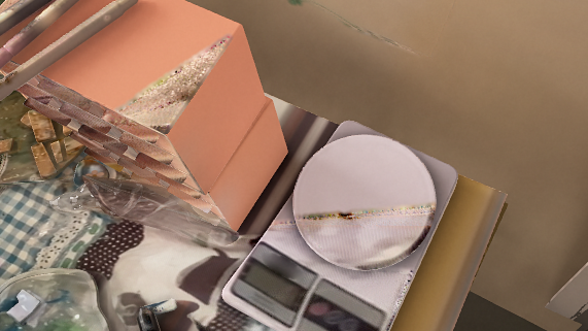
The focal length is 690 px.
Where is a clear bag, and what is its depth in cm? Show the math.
Position in the image: (178, 214)
Edge pixels: (87, 186), (232, 229)
Size in pixels = sqrt((232 - 87)^2 + (229 - 186)^2) = 151 px
True size ≈ 15.4 cm
Depth = focal length * true size / size in pixels = 690 * 15.4 / 151 = 70.4 cm
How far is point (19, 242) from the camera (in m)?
0.69
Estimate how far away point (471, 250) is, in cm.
67.2
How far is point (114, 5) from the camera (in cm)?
50.8
